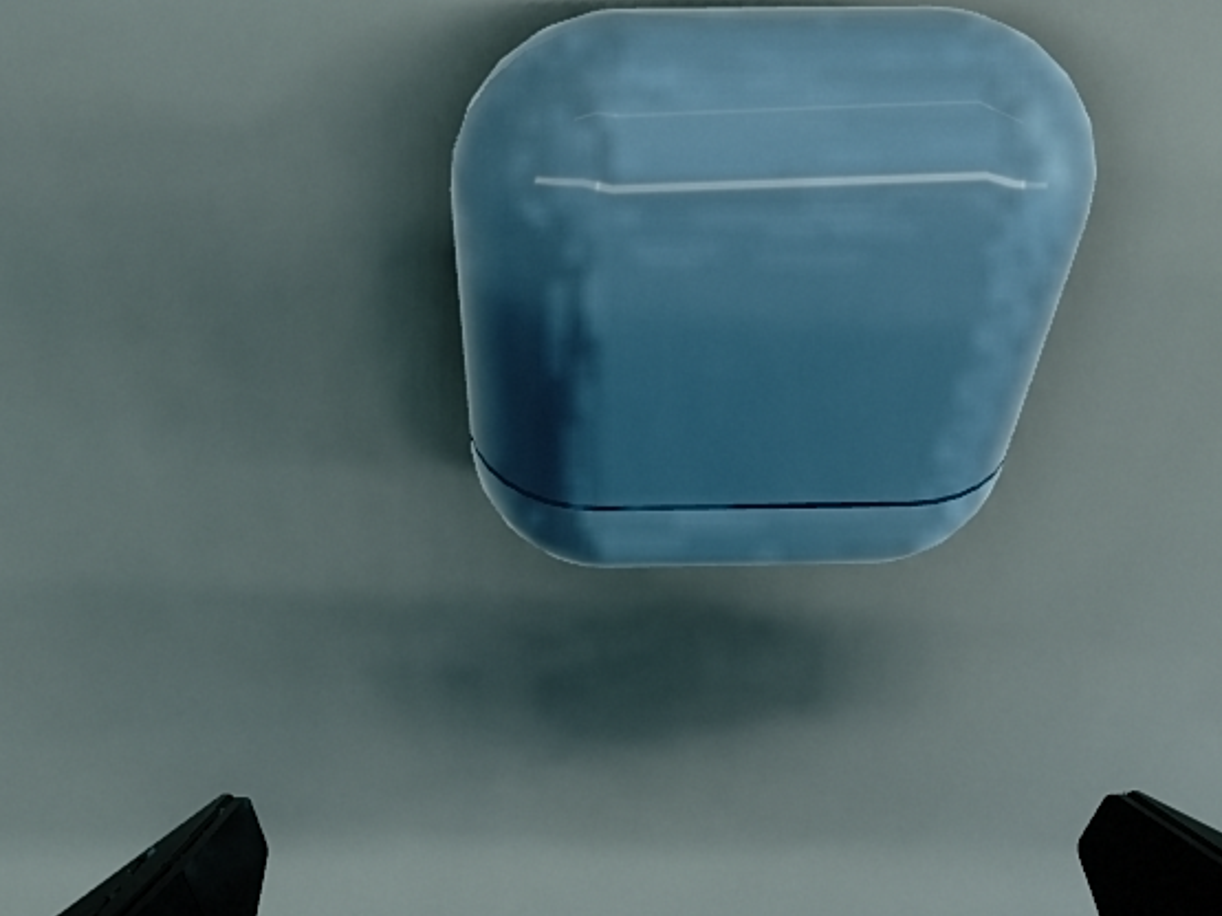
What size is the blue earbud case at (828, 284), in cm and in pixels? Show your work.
Actual span ≈ 4.1 cm
Edges: (460, 291), (1065, 281)
Apparent span = √((1065 − 460)² + (291 − 281)²) = 605 px
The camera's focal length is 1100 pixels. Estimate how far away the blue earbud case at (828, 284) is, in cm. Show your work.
Distance from the camera = focal length × actual span ÷ apparent span = 1100 × 4.1 ÷ 605 = 7.5 cm
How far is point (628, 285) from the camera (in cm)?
7.2
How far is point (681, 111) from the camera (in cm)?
6.8
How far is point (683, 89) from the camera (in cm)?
6.8
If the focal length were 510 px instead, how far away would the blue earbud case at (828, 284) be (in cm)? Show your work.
Distance from the camera = focal length × actual span ÷ apparent span = 510 × 4.1 ÷ 605 = 3.5 cm
